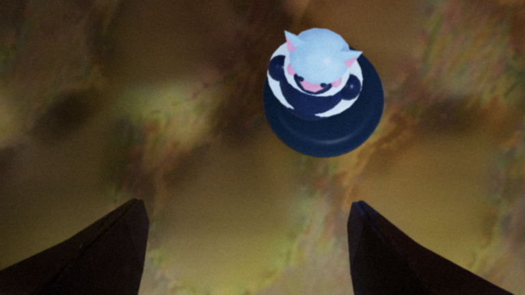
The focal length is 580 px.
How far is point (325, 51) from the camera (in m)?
0.173
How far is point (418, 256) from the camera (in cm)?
10.2
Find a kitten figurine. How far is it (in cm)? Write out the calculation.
Location: (334, 84)
Opposite edges: (273, 53), (358, 95)
Apparent size = sqrt((358 - 273)^2 + (95 - 53)^2) = 95 px
Real size: about 3.2 cm
Distance from the camera = focal length * real size / apparent size = 580 * 3.2 / 95 = 19.5 cm
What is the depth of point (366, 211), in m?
0.134
